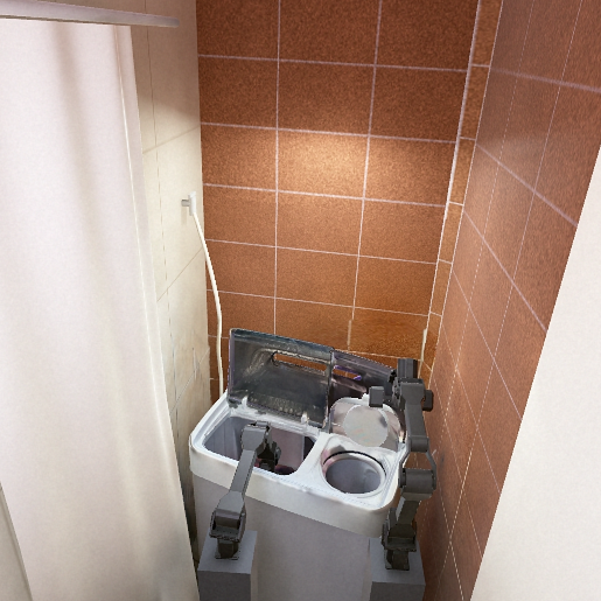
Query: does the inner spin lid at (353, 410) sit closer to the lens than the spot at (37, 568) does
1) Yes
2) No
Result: 2
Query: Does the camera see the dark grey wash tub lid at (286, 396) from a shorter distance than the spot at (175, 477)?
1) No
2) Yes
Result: 1
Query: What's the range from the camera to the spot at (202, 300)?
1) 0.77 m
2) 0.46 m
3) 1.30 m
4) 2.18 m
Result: 4
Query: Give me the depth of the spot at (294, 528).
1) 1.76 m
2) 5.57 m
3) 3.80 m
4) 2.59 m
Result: 1
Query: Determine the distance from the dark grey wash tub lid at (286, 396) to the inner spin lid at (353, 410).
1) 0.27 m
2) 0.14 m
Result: 1
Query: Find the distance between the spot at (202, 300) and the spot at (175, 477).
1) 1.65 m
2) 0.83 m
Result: 2
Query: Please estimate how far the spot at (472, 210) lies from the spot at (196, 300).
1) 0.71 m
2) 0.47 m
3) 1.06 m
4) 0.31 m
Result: 3
